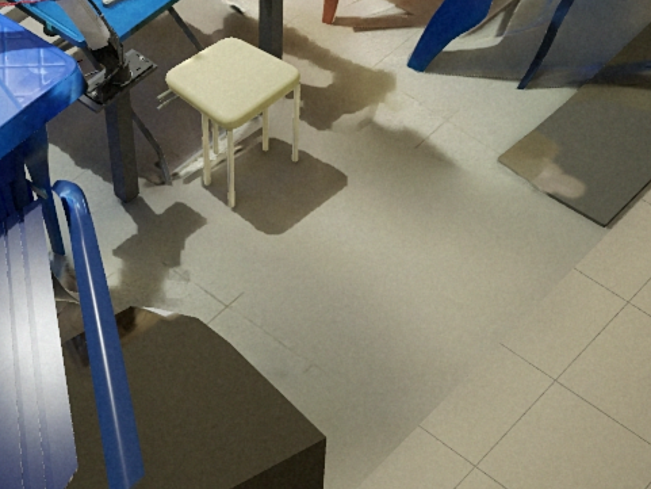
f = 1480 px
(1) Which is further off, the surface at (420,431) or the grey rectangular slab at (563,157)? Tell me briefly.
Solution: Looks like the grey rectangular slab at (563,157).
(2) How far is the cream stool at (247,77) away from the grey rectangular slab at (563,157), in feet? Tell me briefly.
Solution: Straight line: 3.3 ft.
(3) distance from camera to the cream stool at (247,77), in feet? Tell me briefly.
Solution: Estimated at 13.3 ft.
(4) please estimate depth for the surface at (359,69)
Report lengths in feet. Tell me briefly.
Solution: Close to 15.1 ft.
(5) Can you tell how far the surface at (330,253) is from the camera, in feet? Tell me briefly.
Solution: Around 13.5 ft.
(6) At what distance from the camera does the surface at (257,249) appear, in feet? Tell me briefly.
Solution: It's about 13.5 ft away.
